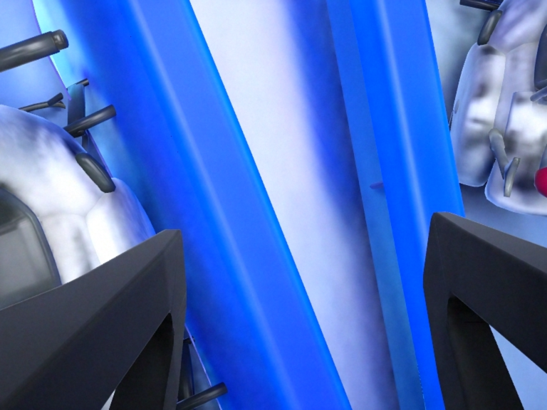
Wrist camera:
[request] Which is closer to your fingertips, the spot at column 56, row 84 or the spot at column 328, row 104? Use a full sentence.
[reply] Out of the spot at column 56, row 84 and the spot at column 328, row 104, the TCP is closer to the spot at column 56, row 84.
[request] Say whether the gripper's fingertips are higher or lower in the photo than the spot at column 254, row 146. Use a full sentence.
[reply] In the photo, the gripper's fingertips appear lower than the spot at column 254, row 146.
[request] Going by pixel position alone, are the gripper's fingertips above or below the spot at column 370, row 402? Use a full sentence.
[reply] In the picture, the gripper's fingertips are above the spot at column 370, row 402.
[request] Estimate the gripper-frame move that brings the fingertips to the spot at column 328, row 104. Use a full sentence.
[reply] The hand-frame displacement from the fingertips to the spot at column 328, row 104 is 1.7 cm to the right, 3.7 cm down and 16.5 cm forward.
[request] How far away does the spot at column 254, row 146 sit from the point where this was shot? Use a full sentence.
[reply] The spot at column 254, row 146 appears at a camera distance of 25.9 cm.
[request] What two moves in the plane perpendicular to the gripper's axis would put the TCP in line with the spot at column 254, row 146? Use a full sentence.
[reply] To center the spot at column 254, row 146 on the tool axis, the gripper moves 1.3 cm to the left and 4.8 cm down.
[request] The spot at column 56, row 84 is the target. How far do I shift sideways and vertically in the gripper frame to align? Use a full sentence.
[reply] Aligning the claw with the spot at column 56, row 84 in the tool frame takes 7.8 cm to the left and 1.3 cm down.
